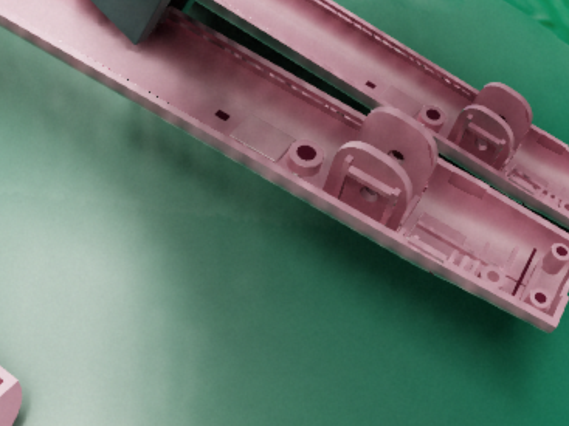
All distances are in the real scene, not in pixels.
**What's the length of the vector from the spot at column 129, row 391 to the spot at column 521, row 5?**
201 millimetres

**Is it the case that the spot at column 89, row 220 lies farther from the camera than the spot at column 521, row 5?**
no

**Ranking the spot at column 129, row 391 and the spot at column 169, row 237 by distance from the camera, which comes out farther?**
the spot at column 169, row 237

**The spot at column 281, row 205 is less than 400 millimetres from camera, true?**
yes

